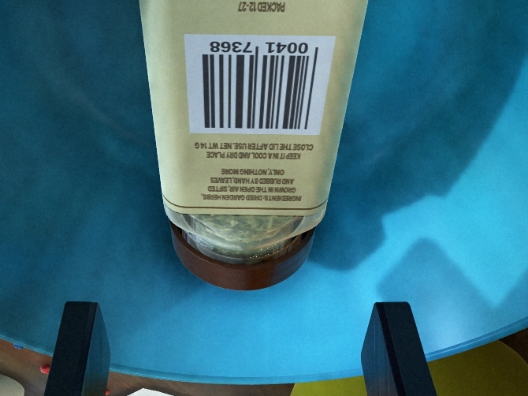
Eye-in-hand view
Prompt: Is pixel (116, 140) to the gripper's left or to its right?
Response: Left

Prompt: Measure the gap from the fingertips to pixel (1, 337). Report lengths in centimetres.
Response: 7.3cm

Prompt: Left or right of the claw is pixel (461, 370)?
Response: Right

Prompt: Find the depth of pixel (461, 370). Report lengths in centimetres.
Response: 26.2cm

Prompt: How far past the fingertips, in the pointing direction, is pixel (116, 140), in centimetres?
Response: 7.2cm

